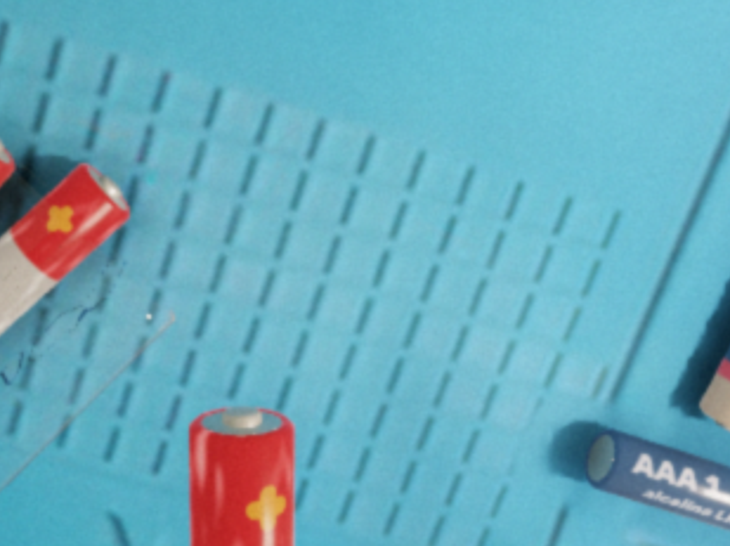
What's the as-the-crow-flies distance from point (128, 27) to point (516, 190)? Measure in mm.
63
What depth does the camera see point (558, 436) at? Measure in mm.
168
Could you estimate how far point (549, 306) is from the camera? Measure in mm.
162
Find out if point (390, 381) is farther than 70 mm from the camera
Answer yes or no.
Yes.
